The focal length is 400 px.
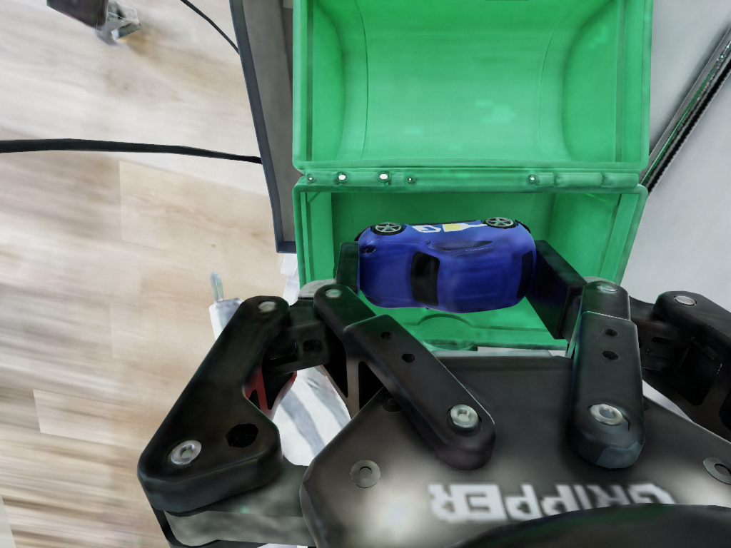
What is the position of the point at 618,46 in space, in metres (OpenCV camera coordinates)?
(0.103, -0.092, 0.164)

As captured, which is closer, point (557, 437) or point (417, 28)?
point (557, 437)

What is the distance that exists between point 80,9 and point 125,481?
134.6 cm

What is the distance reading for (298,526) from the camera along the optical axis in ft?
0.232

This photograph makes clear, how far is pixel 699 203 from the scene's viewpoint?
22.1 cm

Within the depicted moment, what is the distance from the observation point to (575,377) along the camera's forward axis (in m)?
0.081

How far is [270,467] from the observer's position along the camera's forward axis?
0.073 metres

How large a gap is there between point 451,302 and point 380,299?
2.7 centimetres

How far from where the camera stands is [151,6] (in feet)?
2.292

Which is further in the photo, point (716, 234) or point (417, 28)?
point (716, 234)

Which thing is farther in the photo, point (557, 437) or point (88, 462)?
point (88, 462)

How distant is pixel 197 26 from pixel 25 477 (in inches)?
59.34

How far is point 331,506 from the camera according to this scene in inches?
2.54

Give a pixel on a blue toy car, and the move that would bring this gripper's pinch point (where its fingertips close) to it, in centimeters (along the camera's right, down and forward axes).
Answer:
(472, 251), offset (0.7, 0.0, -2.9)

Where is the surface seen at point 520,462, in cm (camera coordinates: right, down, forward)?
(2.7, 3.3, 7.1)

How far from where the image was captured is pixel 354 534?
6.1cm

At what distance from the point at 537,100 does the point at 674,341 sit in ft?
0.410

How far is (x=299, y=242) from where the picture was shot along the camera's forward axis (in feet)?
0.565
